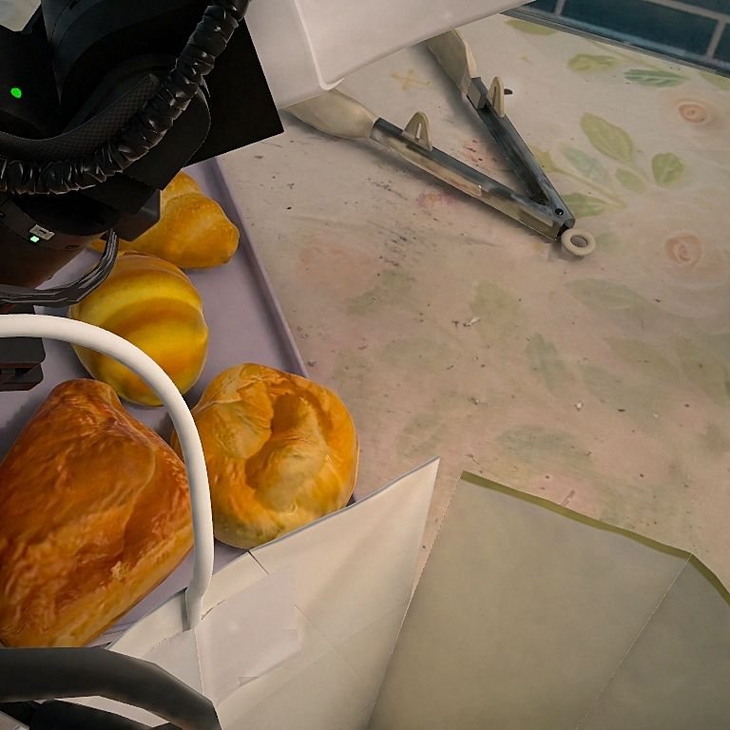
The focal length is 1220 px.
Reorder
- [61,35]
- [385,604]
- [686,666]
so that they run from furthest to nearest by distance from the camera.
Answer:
[61,35] > [385,604] > [686,666]

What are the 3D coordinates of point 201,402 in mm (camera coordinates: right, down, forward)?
(-77, 18, 577)

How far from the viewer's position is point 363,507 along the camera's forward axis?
273 mm

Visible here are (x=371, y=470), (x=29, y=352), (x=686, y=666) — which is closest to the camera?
(x=686, y=666)

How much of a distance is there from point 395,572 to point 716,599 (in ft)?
0.263

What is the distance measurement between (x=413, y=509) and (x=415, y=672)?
82 mm

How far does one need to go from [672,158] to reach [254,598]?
62.3 centimetres

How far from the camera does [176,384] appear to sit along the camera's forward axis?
597 mm

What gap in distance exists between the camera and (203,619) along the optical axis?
0.848 ft

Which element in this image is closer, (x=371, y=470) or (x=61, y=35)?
(x=61, y=35)

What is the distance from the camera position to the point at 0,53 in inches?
15.66

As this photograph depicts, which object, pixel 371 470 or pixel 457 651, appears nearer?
pixel 457 651

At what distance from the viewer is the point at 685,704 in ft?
0.958

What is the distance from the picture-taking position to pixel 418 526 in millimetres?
299

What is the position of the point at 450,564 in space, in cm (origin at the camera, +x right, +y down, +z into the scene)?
(2.1, 5.0, 30.7)

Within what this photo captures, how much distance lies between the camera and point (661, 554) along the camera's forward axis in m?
0.275

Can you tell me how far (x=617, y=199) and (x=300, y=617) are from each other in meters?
0.546

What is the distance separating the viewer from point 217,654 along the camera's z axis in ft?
0.893

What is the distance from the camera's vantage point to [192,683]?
270 mm

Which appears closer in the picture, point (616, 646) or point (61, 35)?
point (616, 646)

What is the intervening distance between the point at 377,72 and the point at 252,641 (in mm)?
615

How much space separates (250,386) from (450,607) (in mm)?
264

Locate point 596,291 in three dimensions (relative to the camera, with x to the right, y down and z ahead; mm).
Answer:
(137, -43, 719)
